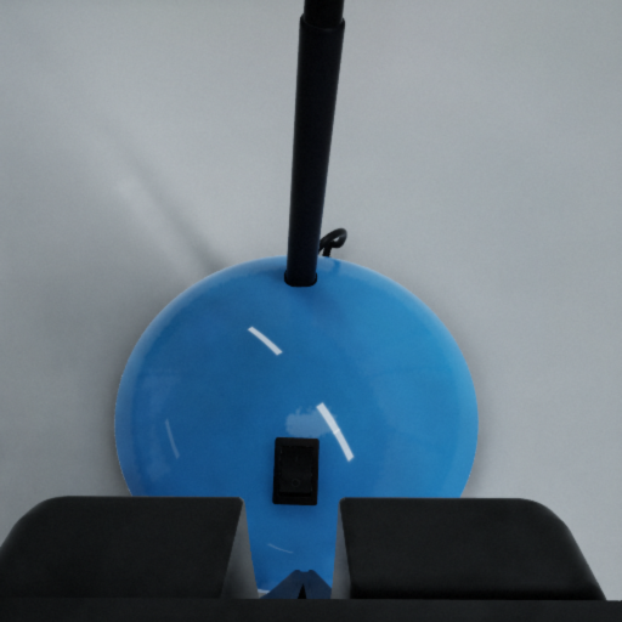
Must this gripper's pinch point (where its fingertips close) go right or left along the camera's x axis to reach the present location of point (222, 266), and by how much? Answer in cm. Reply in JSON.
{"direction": "left", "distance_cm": 4.1}

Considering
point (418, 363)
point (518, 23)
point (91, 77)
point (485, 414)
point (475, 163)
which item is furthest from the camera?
point (518, 23)

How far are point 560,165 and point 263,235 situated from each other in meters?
0.17

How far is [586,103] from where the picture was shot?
344mm

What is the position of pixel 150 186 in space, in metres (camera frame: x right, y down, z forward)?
(-0.087, -0.067, 0.309)

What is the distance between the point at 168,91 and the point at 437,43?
0.18 metres

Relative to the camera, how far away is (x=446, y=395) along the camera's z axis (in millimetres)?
212

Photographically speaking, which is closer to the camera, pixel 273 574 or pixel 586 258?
pixel 273 574

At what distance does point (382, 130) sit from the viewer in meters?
0.33

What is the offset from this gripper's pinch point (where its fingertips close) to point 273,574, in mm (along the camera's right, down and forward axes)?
(-10, 12, 33)

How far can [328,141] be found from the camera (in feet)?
0.57

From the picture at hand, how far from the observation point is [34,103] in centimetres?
35.0

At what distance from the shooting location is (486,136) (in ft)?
1.08

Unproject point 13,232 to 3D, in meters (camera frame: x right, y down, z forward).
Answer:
(-0.152, -0.040, 0.292)

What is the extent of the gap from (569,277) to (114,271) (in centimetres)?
21.8

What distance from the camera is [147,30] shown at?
1.290ft

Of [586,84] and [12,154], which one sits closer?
[12,154]

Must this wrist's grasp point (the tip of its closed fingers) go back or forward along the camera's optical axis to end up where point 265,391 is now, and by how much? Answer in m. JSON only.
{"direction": "forward", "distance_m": 0.042}

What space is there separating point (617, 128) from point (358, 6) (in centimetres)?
19.7

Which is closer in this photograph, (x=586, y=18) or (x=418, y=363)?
(x=418, y=363)

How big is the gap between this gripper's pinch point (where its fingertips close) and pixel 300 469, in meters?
0.04

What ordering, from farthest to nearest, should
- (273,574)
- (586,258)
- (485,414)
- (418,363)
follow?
(586,258), (485,414), (418,363), (273,574)

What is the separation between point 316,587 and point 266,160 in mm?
245

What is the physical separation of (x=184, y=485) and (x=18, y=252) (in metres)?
0.17

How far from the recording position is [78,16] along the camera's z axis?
40.5cm

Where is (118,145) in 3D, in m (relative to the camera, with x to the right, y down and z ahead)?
(-0.111, -0.095, 0.328)

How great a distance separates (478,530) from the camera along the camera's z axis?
0.05 meters
